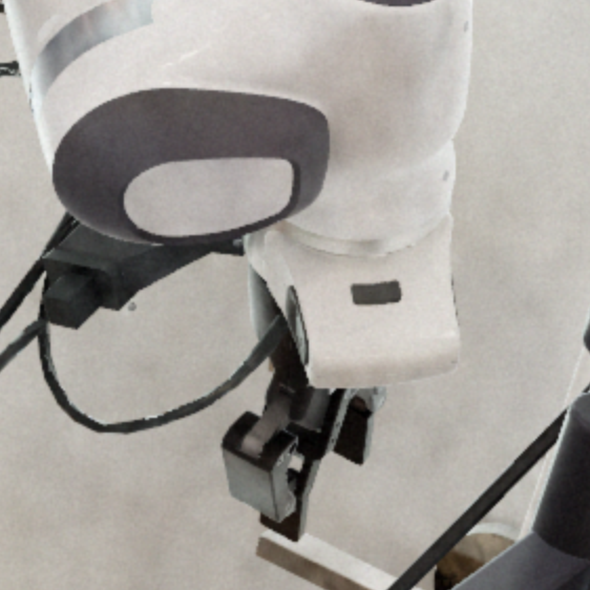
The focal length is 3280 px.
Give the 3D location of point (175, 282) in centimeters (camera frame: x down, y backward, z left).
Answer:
(-0.6, -166.6, 6.1)

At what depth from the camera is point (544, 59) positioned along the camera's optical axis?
1.530m

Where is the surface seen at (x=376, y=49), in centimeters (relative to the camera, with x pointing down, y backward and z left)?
(-9.6, -129.1, -3.2)

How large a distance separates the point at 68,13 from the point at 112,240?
13.5cm

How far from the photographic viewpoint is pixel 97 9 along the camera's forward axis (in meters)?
1.311

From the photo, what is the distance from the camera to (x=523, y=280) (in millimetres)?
1571

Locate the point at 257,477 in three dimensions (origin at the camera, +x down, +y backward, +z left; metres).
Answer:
(0.081, -1.464, 0.017)

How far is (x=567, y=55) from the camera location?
1.524 meters

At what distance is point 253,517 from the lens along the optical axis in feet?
5.541

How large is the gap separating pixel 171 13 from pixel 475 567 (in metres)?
0.426

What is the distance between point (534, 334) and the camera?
62.12 inches

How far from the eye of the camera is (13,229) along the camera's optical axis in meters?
1.704

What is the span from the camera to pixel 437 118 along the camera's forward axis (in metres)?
1.331

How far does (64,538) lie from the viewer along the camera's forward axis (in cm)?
175.2
